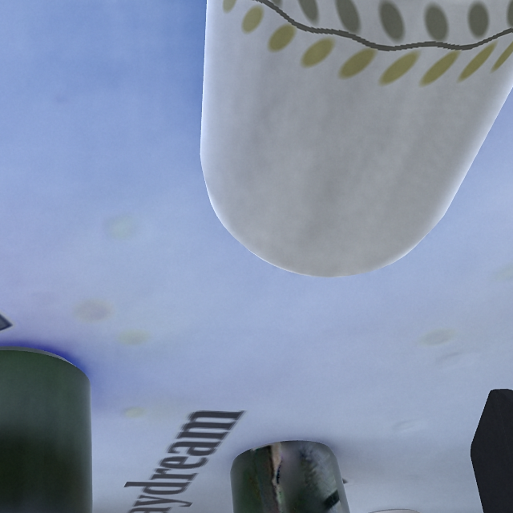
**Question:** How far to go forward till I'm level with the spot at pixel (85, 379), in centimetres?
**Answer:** 15.0 cm

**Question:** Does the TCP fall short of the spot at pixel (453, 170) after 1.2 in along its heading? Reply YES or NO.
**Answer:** YES

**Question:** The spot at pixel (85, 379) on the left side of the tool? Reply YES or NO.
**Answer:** YES

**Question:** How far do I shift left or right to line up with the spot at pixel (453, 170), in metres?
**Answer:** right 0.054 m

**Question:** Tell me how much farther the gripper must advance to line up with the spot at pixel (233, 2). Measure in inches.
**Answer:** 1.8 in

